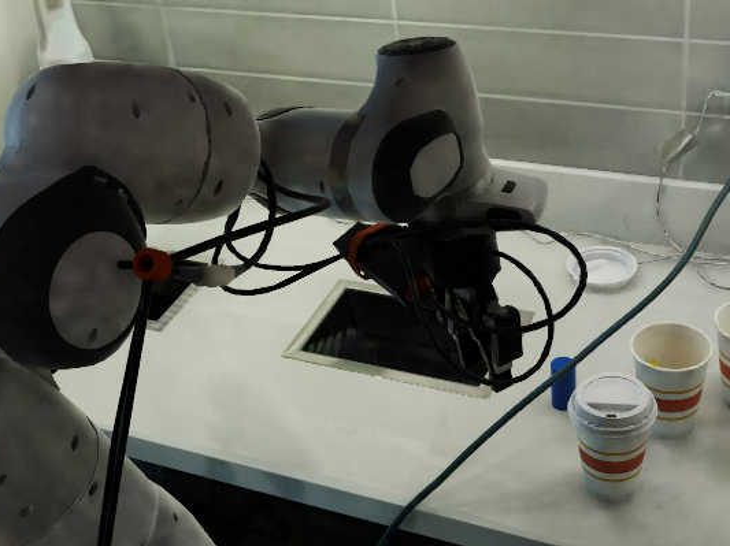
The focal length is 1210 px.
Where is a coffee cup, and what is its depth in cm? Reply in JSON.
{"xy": [623, 457], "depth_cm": 127.3}
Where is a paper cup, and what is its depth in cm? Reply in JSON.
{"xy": [685, 356], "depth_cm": 138.8}
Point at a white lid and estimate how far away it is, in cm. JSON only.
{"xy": [625, 394], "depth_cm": 127.2}
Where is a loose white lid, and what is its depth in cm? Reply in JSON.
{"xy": [621, 267], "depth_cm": 167.4}
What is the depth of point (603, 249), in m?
1.693
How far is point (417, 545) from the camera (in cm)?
138.7
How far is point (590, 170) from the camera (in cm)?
170.2
